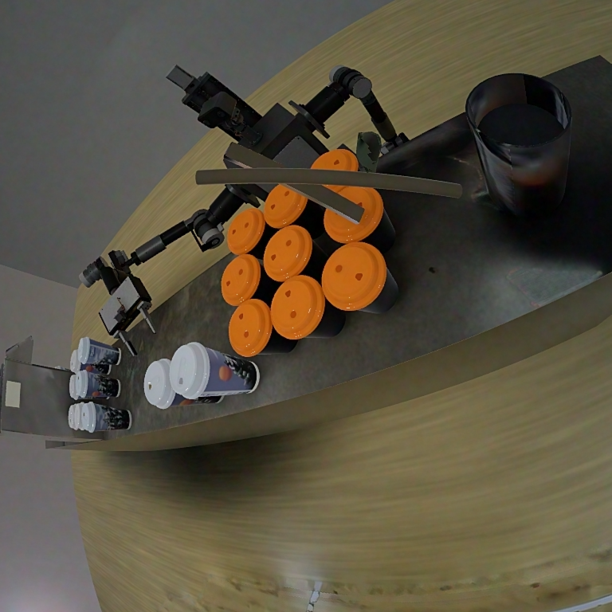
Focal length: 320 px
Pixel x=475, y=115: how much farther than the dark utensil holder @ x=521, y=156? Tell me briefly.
Approximately 0.055 metres.
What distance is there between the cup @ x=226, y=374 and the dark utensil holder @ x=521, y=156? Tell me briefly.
Just about 0.496 metres.
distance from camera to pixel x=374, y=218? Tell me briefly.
Maybe 0.389 metres.
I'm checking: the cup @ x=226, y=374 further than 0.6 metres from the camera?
No.
